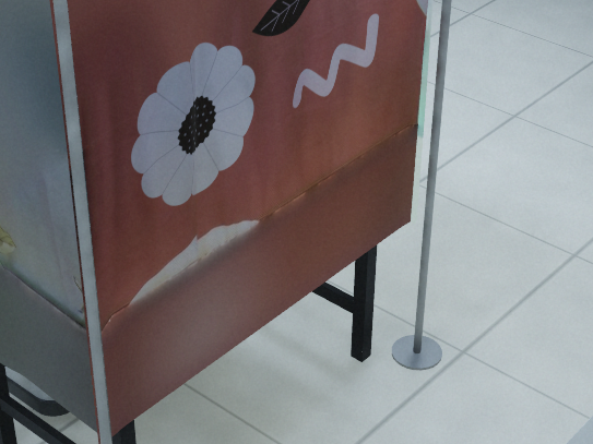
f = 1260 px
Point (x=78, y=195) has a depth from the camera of 7 feet.
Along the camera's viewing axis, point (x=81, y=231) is 7 feet out.
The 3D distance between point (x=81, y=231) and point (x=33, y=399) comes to 4 feet.
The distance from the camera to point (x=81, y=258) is 7 feet.
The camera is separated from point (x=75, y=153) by 7 feet.
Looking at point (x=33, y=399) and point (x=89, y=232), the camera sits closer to point (x=89, y=232).
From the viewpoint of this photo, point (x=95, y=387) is 8 feet away.
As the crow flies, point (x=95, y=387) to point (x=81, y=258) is 1 foot.
